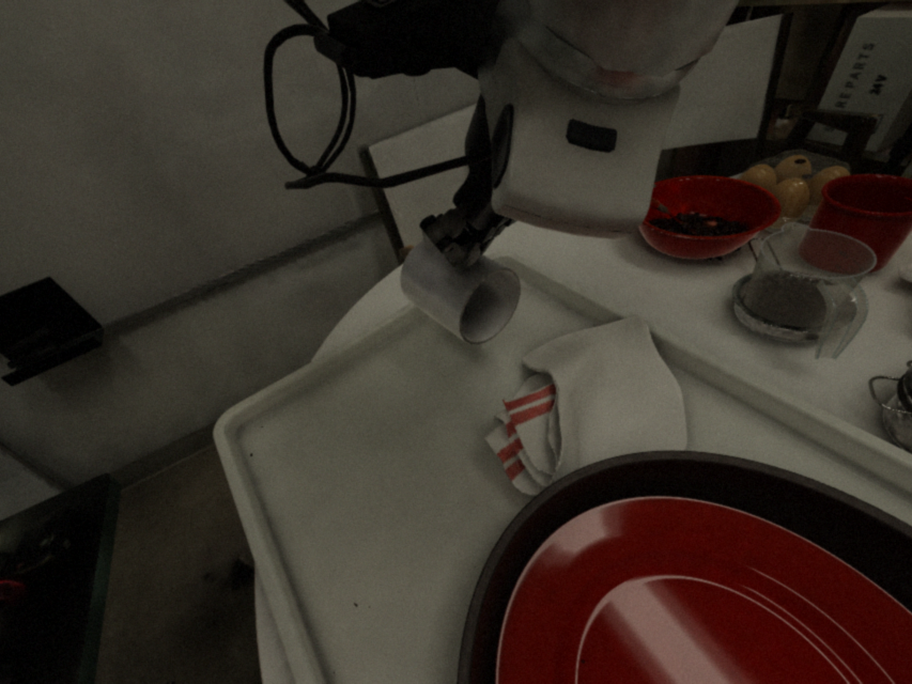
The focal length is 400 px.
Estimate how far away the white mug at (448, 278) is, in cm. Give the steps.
Real span ~ 12.4 cm
Edges: (409, 252), (509, 319)
Apparent span = sqrt((509 - 409)**2 + (319 - 252)**2) = 120 px
Depth = focal length * real span / apparent span = 400 * 12.4 / 120 = 41.3 cm
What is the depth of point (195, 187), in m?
0.95
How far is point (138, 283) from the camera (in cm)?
101.1
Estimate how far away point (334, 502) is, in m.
0.39
